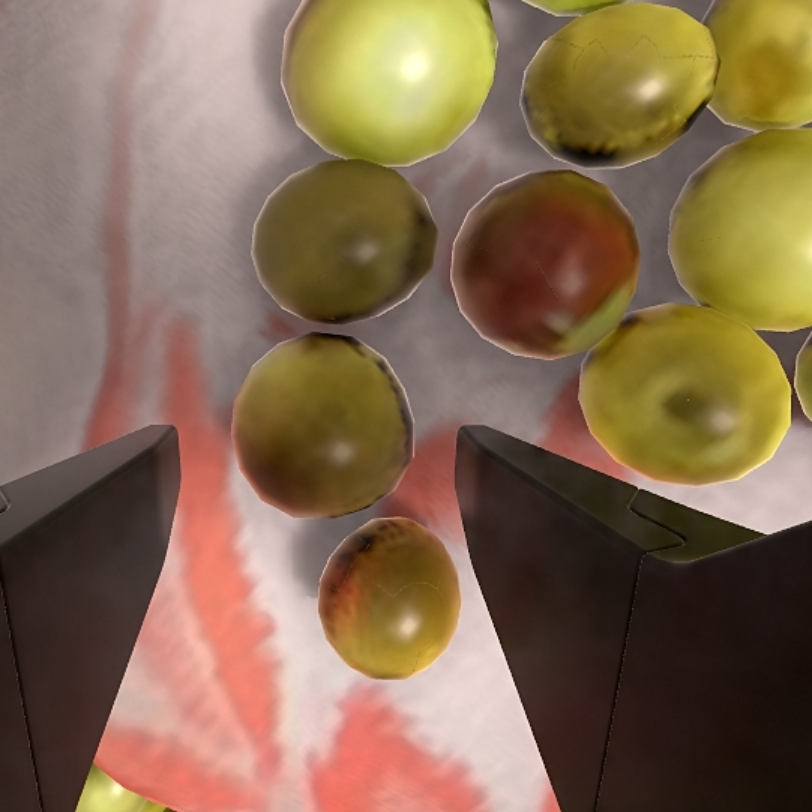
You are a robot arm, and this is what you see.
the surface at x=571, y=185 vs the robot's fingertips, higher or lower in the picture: Higher
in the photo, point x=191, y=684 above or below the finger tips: Below
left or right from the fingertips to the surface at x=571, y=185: Right
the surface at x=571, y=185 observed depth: 4 inches
